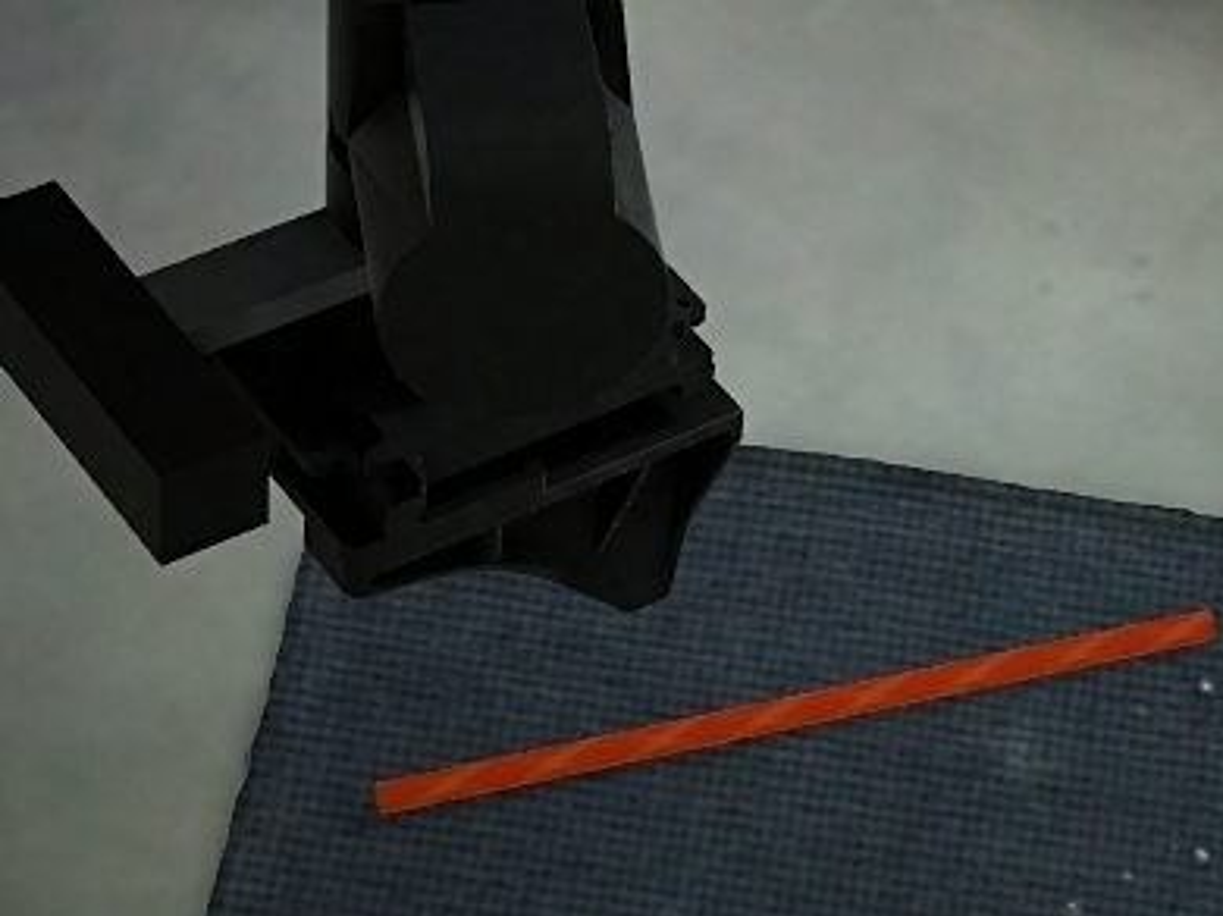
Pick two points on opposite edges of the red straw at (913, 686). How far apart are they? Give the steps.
Physical size ≈ 22.5 cm
Edge pixels: (376, 799), (1213, 624)
Size in the image = √((1213 - 376)² + (799 - 624)²) = 855 px
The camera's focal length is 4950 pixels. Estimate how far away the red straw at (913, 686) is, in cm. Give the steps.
Distance = focal length × physical size / size in the image = 4950 × 22.5 / 855 = 130.3 cm
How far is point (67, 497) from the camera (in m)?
1.32
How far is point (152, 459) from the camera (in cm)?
98.7
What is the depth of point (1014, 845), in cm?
127.0
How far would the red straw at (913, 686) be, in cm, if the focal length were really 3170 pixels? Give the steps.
Distance = focal length × physical size / size in the image = 3170 × 22.5 / 855 = 83.4 cm
